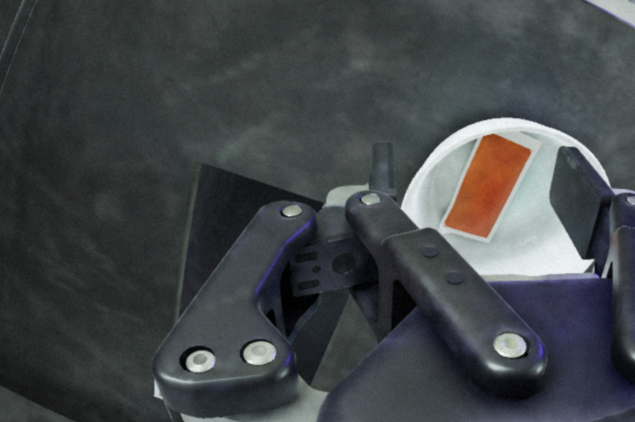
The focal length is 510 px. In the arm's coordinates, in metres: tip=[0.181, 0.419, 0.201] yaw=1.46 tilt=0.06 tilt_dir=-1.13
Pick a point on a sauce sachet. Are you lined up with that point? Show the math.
Sauce sachet: at (474, 220)
Where the gripper would land: (446, 65)
Gap right in the picture: about 0.024 m
Gap up in the picture: about -0.094 m
Picture right, in the arm's axes = (cos(yaw), sin(yaw)) = (cos(1.46), sin(1.46)) = (0.111, 0.994)
Picture up, in the arm's axes = (-sin(yaw), cos(yaw)) = (-0.994, 0.111)
Move = gap right * picture right + gap up * picture up = 0.024 * (0.111, 0.994) + (-0.094) * (-0.994, 0.111) = (0.096, 0.013) m
Target = tip + move = (0.181, 0.419) + (0.096, 0.013) = (0.277, 0.432) m
Distance to move = sqrt(0.096^2 + 0.013^2) = 0.097 m
Lined up (within 0.02 m)? 0.097 >= 0.02, so no
